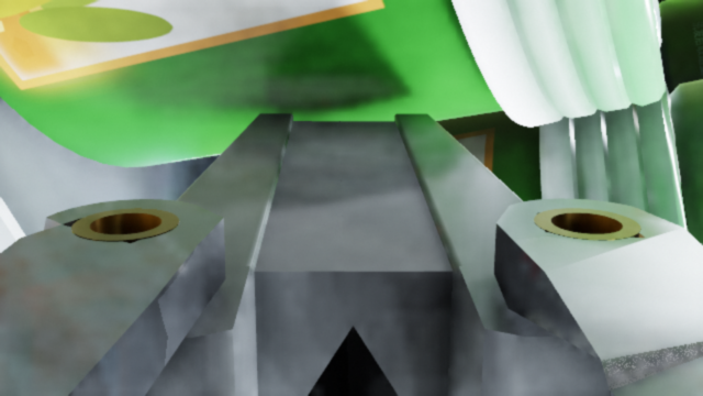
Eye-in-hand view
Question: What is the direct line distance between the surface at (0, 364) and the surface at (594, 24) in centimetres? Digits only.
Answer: 7.7

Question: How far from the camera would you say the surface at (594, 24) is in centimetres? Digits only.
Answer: 9.0

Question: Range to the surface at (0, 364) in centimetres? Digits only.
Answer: 3.0

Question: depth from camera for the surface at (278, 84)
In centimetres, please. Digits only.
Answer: 11.0

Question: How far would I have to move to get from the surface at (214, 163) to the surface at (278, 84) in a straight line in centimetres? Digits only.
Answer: 3.0

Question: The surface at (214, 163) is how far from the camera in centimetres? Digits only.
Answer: 8.2

